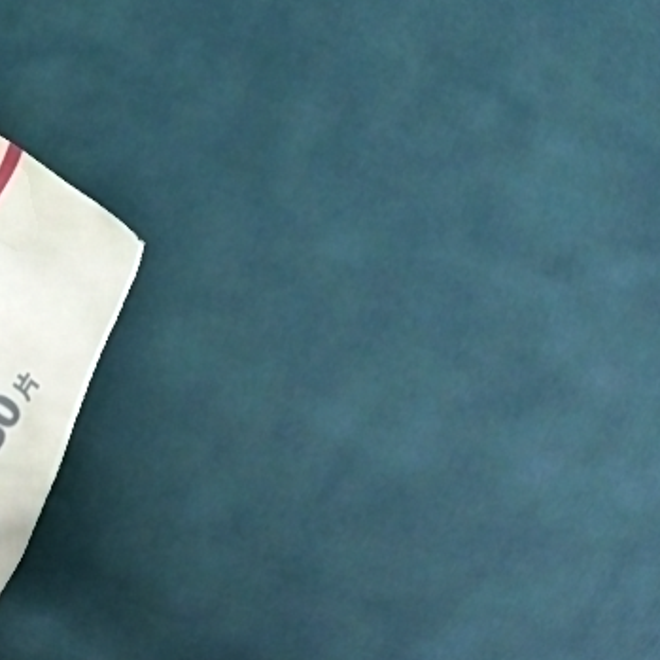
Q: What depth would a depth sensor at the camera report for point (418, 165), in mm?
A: 149mm
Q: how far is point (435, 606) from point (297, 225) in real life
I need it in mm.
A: 93mm
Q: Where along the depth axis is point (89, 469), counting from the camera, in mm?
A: 144mm
